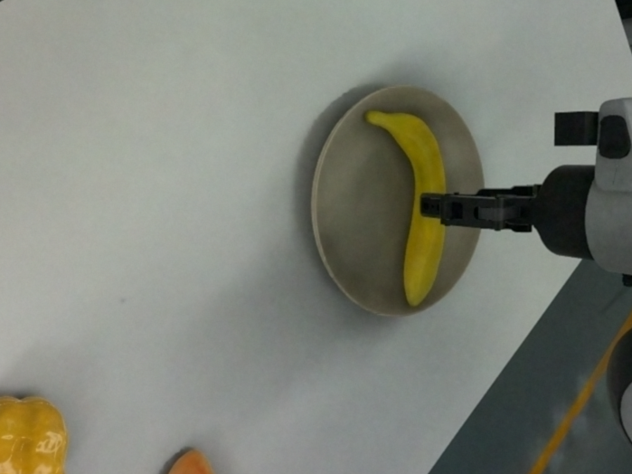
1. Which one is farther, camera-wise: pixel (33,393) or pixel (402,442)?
pixel (402,442)
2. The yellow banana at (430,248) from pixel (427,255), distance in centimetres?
0.8 centimeters
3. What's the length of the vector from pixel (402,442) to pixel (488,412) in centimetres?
146.2 centimeters
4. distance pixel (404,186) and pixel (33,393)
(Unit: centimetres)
37.3 centimeters
